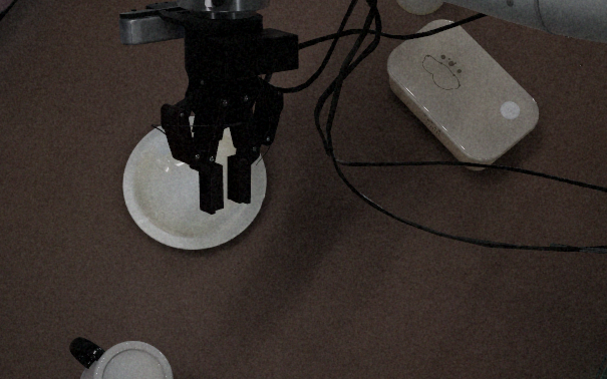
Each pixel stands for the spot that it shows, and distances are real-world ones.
point x=120, y=245 ↔ point x=189, y=365 distance:
0.18 m
point x=537, y=352 depth estimate:
1.26 m
lens-to-point x=497, y=91 distance:
1.32 m
